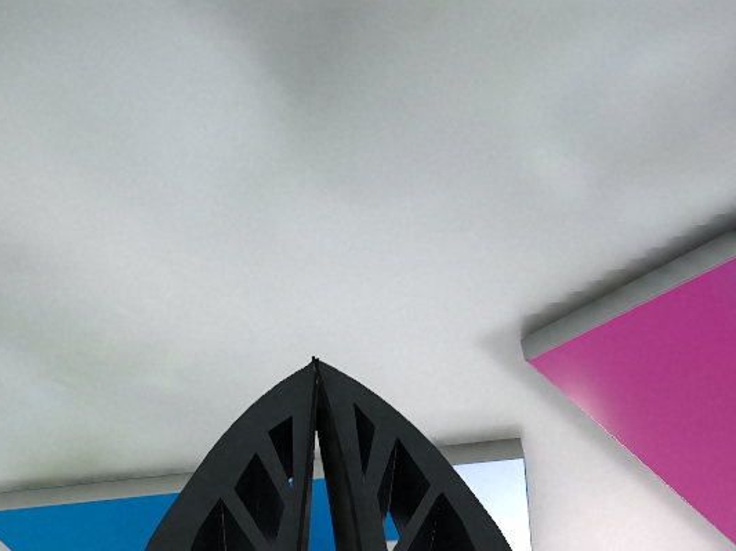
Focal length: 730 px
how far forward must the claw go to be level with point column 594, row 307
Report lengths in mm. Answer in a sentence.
I'd say 39 mm.
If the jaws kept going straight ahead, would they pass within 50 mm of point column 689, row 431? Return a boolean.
False
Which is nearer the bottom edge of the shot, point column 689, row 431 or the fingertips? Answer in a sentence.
Point column 689, row 431 is closer to the bottom edge than the fingertips.
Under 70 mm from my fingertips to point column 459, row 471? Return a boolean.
False
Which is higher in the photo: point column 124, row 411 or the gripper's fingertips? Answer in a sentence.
The gripper's fingertips are higher in the photo.
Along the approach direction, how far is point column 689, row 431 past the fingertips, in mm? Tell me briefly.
38 mm along the approach axis.
